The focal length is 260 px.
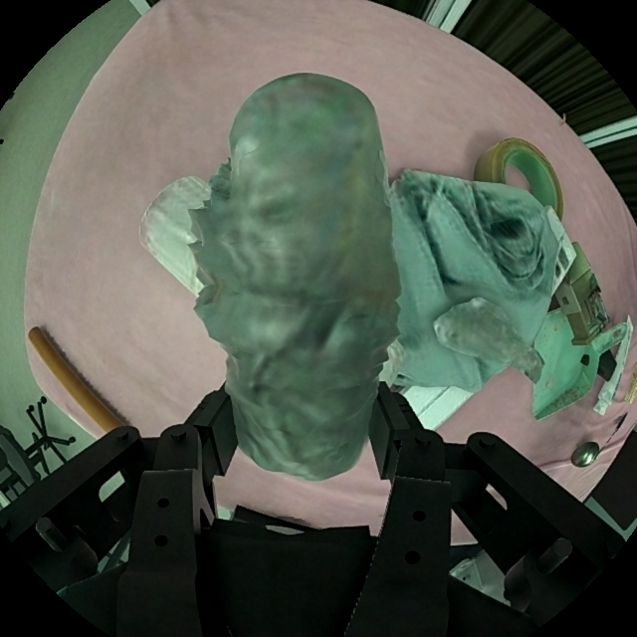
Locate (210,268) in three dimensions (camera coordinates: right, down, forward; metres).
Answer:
(-0.037, -0.017, 0.083)

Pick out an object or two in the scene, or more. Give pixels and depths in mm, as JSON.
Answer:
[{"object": "black handled utensil", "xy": [580, 452], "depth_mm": 268}, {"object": "white toothpaste tube", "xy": [606, 391], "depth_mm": 241}, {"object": "tape roll", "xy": [532, 160], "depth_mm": 169}, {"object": "brown wooden rolling pin", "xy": [87, 399], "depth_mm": 233}]

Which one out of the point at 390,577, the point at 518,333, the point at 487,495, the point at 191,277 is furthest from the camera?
the point at 518,333

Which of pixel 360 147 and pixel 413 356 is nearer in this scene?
pixel 360 147

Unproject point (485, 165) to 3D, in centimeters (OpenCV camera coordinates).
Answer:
(15.5, -14.2, 18.0)

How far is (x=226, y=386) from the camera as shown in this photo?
0.300ft

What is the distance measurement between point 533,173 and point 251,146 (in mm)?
299

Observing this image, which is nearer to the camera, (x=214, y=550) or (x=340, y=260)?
(x=214, y=550)

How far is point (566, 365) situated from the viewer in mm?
245

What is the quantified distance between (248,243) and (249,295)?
0.60 inches

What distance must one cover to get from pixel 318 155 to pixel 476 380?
0.229 m

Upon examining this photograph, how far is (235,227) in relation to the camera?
7.3 centimetres

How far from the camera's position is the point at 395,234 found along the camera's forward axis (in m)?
0.204

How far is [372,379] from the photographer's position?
0.083 meters

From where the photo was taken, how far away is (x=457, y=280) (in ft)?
0.625

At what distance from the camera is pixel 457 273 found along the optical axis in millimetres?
188

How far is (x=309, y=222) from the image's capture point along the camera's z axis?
6.4 cm

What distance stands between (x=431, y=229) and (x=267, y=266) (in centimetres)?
17.4
